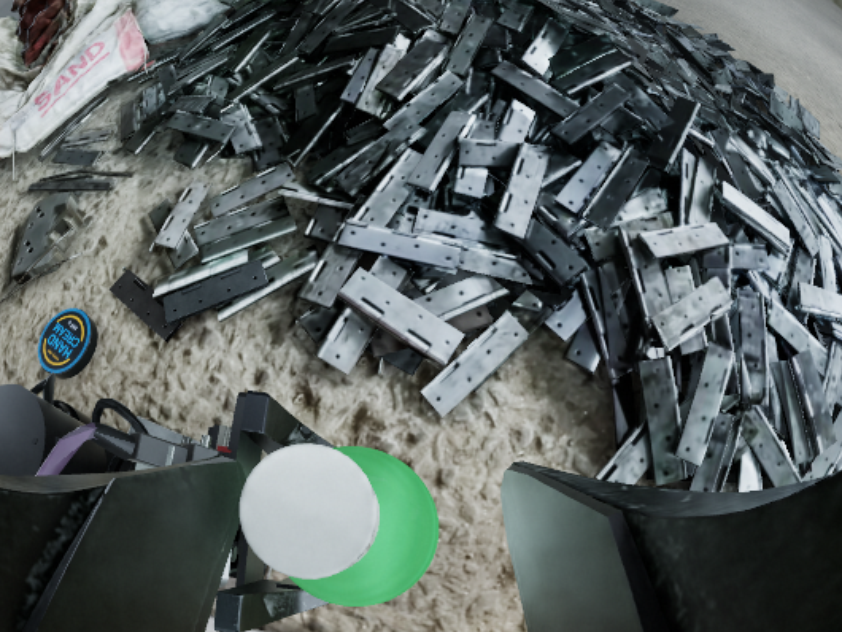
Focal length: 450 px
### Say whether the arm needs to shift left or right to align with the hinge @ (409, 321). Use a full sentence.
The side of the gripper that the hinge @ (409, 321) is on is the right.

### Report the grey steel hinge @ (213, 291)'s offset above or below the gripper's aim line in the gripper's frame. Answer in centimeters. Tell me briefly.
Move 12.9 cm down.

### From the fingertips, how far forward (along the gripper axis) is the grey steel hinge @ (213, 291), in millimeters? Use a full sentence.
Moving straight along its axis, the tool tip reaches the level of the grey steel hinge @ (213, 291) after 344 mm.

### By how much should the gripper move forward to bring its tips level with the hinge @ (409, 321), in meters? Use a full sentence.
Projected onto the approach axis, the distance from the fingertips to the hinge @ (409, 321) comes to 0.295 m.

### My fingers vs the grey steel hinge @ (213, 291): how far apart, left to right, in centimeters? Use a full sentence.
The arm's lateral step to align the jaws with the grey steel hinge @ (213, 291) is 19.6 cm left.

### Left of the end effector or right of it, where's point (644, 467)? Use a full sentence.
For alignment with point (644, 467), the direction of travel is right.

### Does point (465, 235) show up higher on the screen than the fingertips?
Yes.

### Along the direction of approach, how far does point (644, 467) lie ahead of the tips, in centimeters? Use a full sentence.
Projected onto the approach axis, the distance from the fingertips to point (644, 467) comes to 17.6 cm.

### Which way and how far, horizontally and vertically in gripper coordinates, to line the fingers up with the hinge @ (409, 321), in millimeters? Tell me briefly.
You'd move 16 mm right and 137 mm down.

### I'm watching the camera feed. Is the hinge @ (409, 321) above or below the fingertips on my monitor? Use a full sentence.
The hinge @ (409, 321) appears above the fingertips in the picture.

